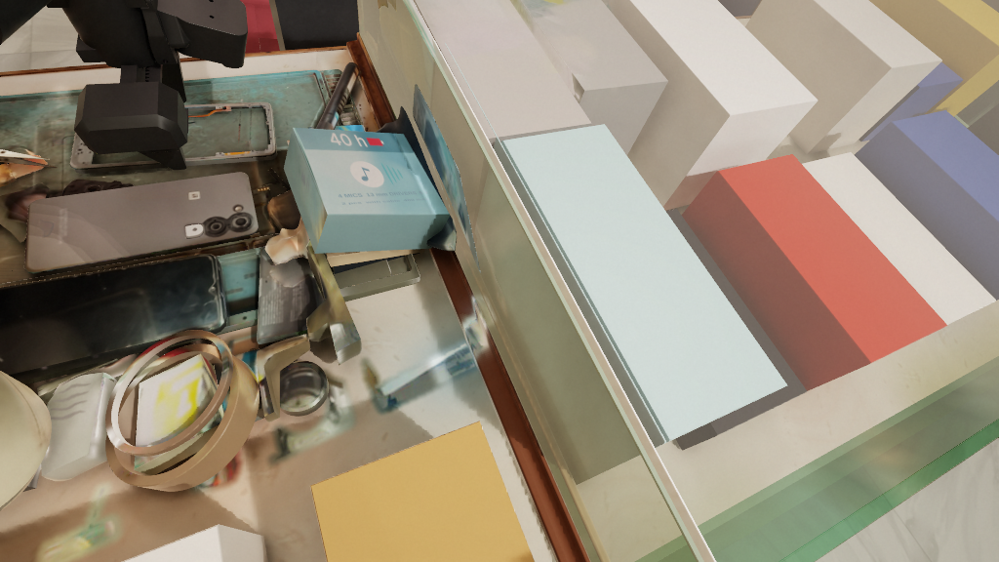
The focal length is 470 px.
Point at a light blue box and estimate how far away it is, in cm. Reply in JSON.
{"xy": [382, 209], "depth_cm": 35.6}
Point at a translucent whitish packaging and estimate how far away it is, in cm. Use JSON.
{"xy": [83, 412], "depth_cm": 29.4}
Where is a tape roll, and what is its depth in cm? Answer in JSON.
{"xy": [114, 397], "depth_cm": 31.1}
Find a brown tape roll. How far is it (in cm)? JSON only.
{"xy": [234, 417], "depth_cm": 29.7}
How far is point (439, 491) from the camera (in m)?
0.241
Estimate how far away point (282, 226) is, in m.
0.410
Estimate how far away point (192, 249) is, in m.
0.392
